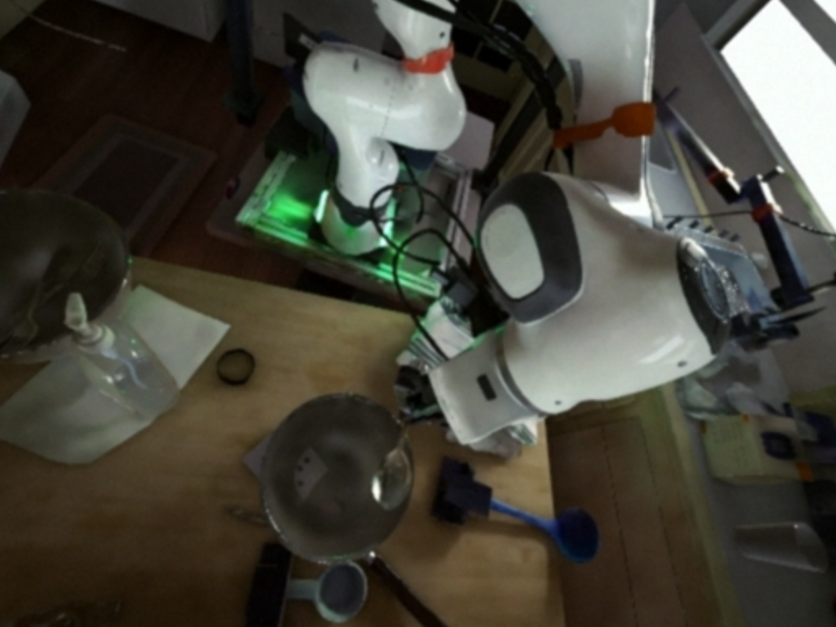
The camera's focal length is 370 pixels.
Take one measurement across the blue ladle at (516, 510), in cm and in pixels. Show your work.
Real size ≈ 31.3 cm
Edge pixels: (437, 486), (600, 536)
Apparent size = √((600 − 437)² + (536 − 486)²) = 170 px
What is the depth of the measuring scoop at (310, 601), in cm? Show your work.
Real size ≈ 15.0 cm
Edge pixels: (251, 586), (356, 613)
Apparent size = √((356 − 251)² + (613 − 586)²) = 108 px
Depth = focal length × real size ÷ apparent size = 370 × 15.0 ÷ 108 = 51.4 cm
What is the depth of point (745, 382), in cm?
108.7
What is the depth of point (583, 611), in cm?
108.8
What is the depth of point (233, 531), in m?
0.54
